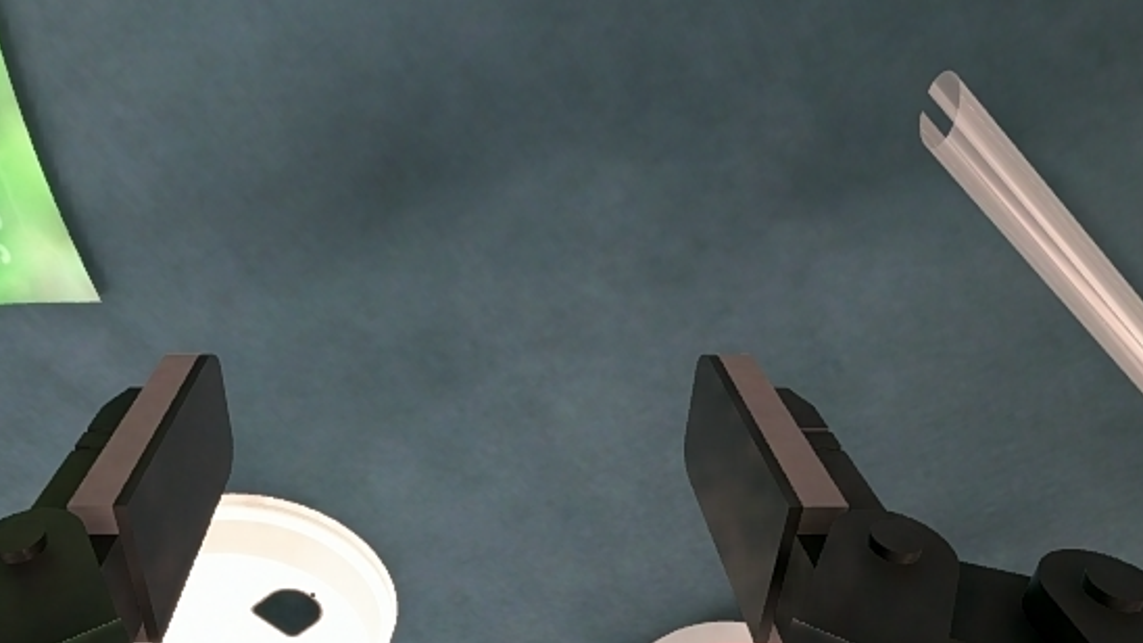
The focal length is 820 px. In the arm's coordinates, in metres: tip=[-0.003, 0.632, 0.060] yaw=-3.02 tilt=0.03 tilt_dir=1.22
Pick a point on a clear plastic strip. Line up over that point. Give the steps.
Clear plastic strip: at (1014, 199)
Going straight down, the gripper lands at: (462, 257)
Gap right in the picture ≈ 0.106 m
Gap up in the picture ≈ 0.018 m
Picture right, in the arm's axes = (cos(yaw), sin(yaw)) = (cos(-3.02), sin(-3.02)) = (-0.993, -0.121)
Picture up, in the arm's axes = (-sin(yaw), cos(yaw)) = (0.121, -0.993)
Move = gap right × picture right + gap up × picture up = 0.106 × (-0.993, -0.121) + 0.018 × (0.121, -0.993) = (-0.103, -0.031) m
Goal = tip + move = (-0.003, 0.632) + (-0.103, -0.031) = (-0.106, 0.601) m
Distance to move = √((-0.103)² + (-0.031)²) = 0.108 m
Lined up before moving (within 0.02 m)? 0.108 ≥ 0.02, so no
